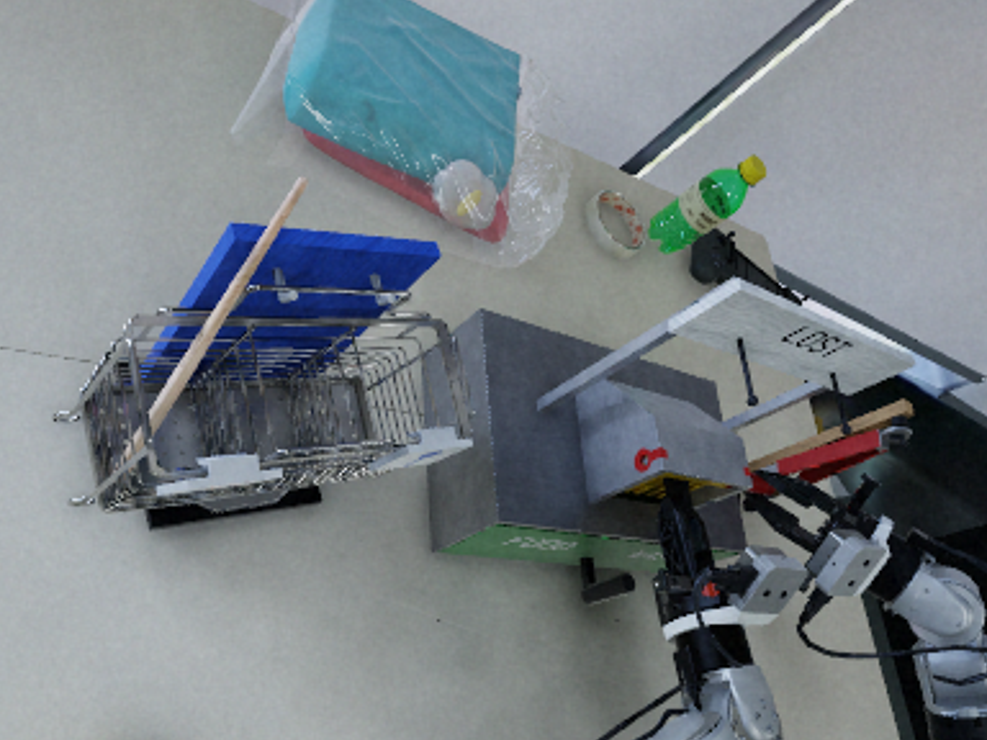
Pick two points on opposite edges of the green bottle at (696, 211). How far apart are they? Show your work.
Physical span ≈ 12.8 cm
Edge pixels: (657, 241), (742, 177)
Span in pixels = √((742 - 657)² + (241 - 177)²) = 106 px
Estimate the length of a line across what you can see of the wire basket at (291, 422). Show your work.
Physical span ≈ 23.4 cm
Edge pixels: (85, 438), (459, 344)
Span in pixels = √((459 - 85)² + (438 - 344)²) = 386 px
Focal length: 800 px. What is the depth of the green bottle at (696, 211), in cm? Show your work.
Distance = focal length · physical span / span in pixels = 800 · 12.8 / 106 = 96.6 cm
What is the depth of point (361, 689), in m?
0.59
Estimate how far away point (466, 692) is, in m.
0.64
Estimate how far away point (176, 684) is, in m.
0.51
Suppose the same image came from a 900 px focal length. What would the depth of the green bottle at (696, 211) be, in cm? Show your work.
Distance = focal length · physical span / span in pixels = 900 · 12.8 / 106 = 108.7 cm
